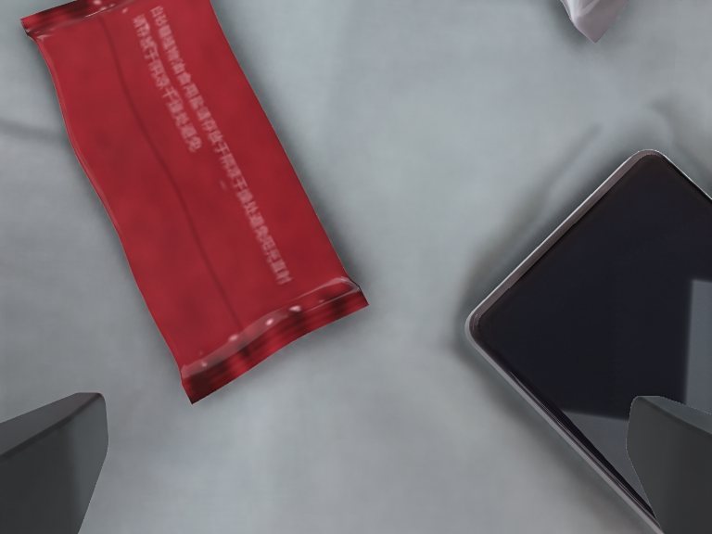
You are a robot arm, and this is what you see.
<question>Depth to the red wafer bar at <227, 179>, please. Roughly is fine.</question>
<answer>18 centimeters.</answer>
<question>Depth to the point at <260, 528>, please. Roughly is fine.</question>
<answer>17 centimeters.</answer>
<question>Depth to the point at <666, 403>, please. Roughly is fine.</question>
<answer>10 centimeters.</answer>
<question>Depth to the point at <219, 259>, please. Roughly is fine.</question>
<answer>18 centimeters.</answer>
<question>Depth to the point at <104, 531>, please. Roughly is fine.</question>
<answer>17 centimeters.</answer>
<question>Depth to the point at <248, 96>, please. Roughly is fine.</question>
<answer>18 centimeters.</answer>
